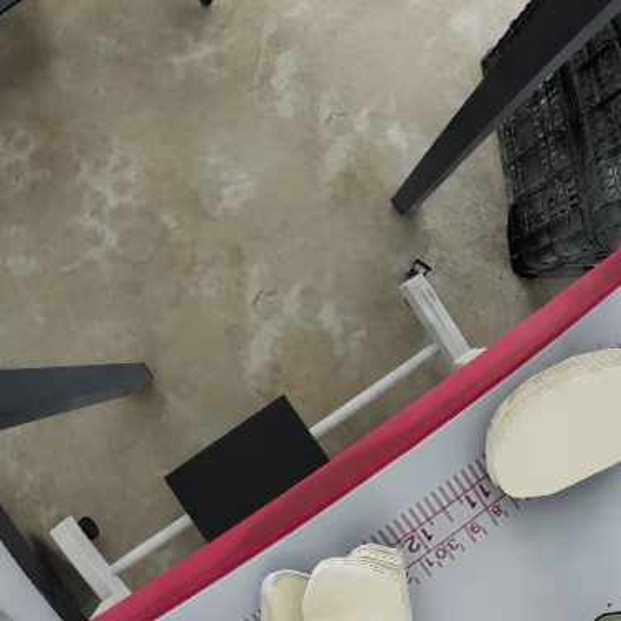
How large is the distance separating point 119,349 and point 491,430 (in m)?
0.88

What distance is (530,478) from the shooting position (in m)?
0.14

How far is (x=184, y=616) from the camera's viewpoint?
14.5 cm

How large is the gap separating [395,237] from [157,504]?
71.3cm

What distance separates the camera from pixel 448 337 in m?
0.84

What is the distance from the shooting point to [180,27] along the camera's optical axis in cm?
98.7

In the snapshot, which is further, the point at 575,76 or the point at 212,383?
the point at 212,383

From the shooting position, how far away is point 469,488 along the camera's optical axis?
155 mm

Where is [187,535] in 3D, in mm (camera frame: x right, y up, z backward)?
(-257, -440, -896)

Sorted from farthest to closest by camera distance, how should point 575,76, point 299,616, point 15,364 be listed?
point 15,364 > point 575,76 > point 299,616

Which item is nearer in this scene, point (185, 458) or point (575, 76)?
point (575, 76)

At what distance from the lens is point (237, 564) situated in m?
0.15

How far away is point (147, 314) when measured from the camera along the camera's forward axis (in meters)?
0.93

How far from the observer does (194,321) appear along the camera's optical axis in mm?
934

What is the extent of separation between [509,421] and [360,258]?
32.63 inches

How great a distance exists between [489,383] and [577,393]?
0.100 ft

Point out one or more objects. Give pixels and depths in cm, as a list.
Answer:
- black plastic crate (534, 250): 89.1 cm

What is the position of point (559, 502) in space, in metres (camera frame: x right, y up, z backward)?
(0.091, -0.071, -0.156)
